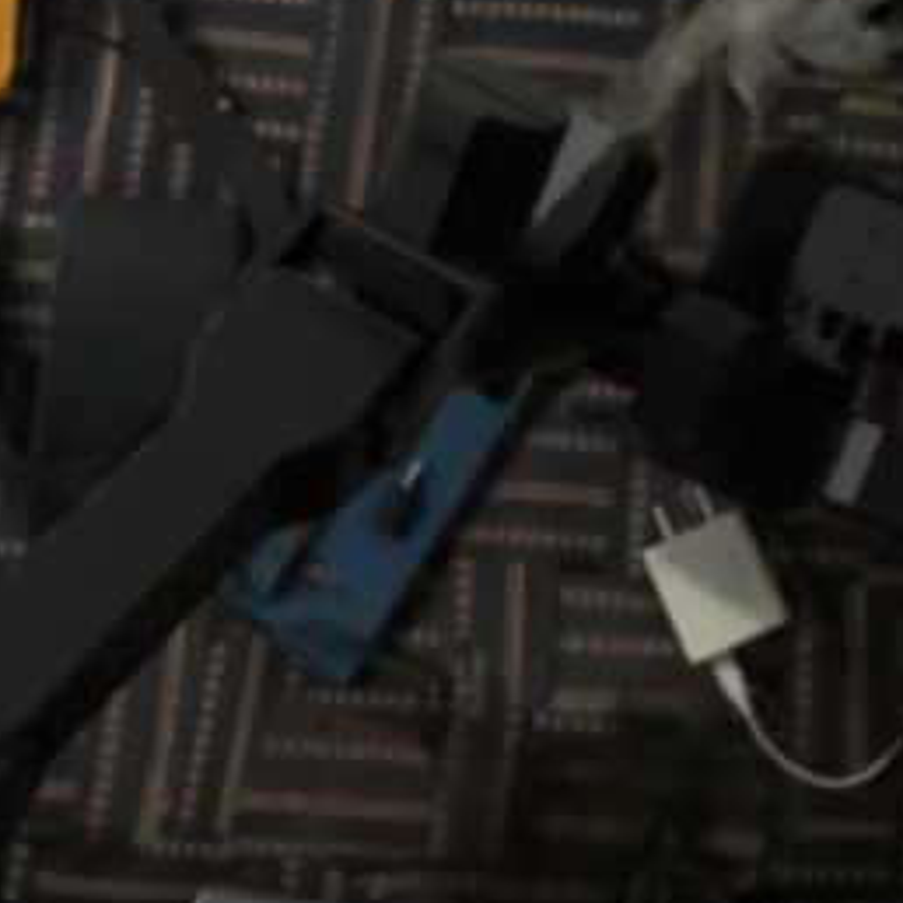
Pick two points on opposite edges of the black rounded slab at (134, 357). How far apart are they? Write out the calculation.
Actual size ≈ 11.8 cm
Opposite edges: (123, 447), (154, 199)
Size in the image = sqrt((154 - 123)^2 + (447 - 199)^2) = 250 px
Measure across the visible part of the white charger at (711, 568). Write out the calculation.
Actual size ≈ 4.8 cm
Opposite edges: (658, 593), (755, 548)
Size in the image = sqrt((755 - 658)^2 + (593 - 548)^2) = 107 px
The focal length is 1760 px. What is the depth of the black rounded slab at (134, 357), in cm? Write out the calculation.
Depth = focal length * actual size / size in the image = 1760 * 11.8 / 250 = 83.1 cm
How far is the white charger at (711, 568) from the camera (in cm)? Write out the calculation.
Depth = focal length * actual size / size in the image = 1760 * 4.8 / 107 = 79.0 cm
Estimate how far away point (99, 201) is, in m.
0.835
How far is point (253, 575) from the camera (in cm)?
81.7
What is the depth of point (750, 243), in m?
0.817
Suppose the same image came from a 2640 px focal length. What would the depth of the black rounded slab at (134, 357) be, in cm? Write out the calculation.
Depth = focal length * actual size / size in the image = 2640 * 11.8 / 250 = 124.6 cm
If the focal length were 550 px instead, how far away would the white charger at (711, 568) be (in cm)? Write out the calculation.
Depth = focal length * actual size / size in the image = 550 * 4.8 / 107 = 24.7 cm
